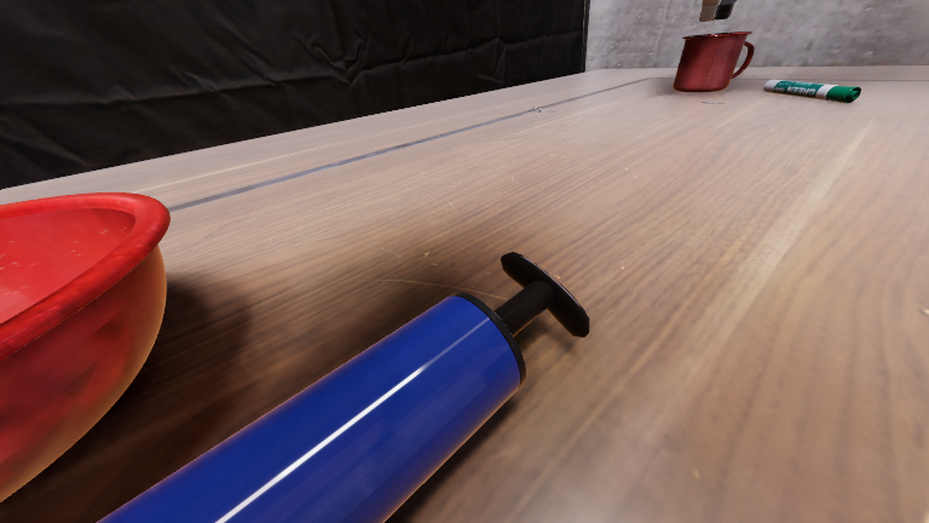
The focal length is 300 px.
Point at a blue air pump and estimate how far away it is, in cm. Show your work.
Location: (336, 443)
Edge pixels: (317, 380), (400, 506)
Apparent span = √((400 - 317)² + (506 - 380)²) = 151 px
True span ≈ 3.3 cm
Depth = focal length × true span / apparent span = 300 × 3.3 / 151 = 6.6 cm
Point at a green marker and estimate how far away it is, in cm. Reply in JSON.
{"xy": [771, 86], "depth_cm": 46.3}
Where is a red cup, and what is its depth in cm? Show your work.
Location: (697, 59)
Edge pixels: (679, 61), (751, 61)
Apparent span = 751 - 679 = 72 px
True span ≈ 11.8 cm
Depth = focal length × true span / apparent span = 300 × 11.8 / 72 = 49.2 cm
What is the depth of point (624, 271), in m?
0.149
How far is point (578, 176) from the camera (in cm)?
25.5
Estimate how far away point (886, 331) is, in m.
0.111
